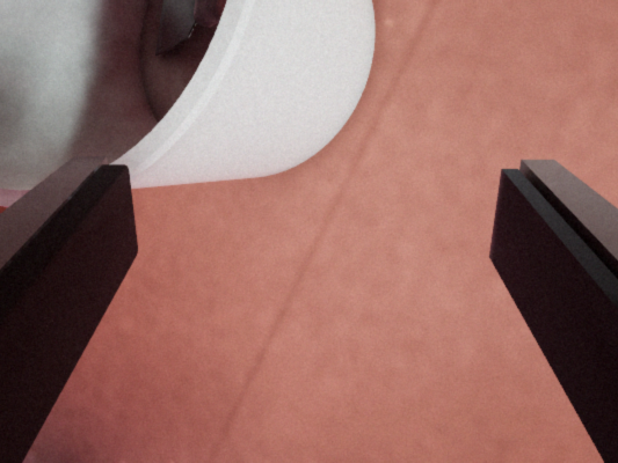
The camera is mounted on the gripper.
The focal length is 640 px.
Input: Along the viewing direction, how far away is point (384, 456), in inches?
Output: roughly 15.8 inches
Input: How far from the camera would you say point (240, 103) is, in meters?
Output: roughly 0.260 meters
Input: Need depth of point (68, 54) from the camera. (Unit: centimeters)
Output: roughly 39.5 centimeters
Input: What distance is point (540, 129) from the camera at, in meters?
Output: roughly 0.358 meters
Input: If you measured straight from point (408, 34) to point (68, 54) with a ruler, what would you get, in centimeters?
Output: roughly 21.0 centimeters
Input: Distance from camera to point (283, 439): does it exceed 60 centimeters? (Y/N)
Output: N
